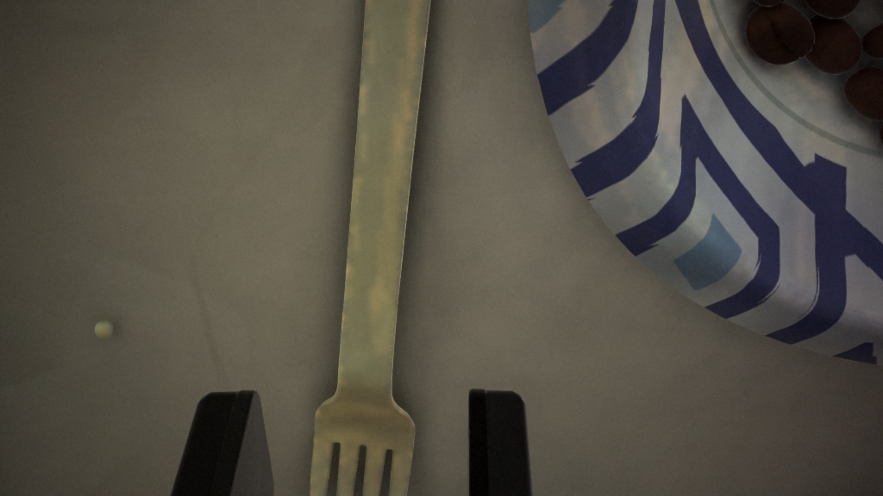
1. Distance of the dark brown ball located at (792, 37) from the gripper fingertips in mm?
88 millimetres
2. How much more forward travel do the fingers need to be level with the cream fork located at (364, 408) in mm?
63 millimetres
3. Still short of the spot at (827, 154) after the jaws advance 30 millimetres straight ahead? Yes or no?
Yes
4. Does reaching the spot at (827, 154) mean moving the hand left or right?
Right
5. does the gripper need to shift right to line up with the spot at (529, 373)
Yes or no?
Yes
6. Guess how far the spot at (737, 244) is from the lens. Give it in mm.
122 millimetres
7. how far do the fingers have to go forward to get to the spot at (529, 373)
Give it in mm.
67 millimetres
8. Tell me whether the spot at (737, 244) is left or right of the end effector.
Right
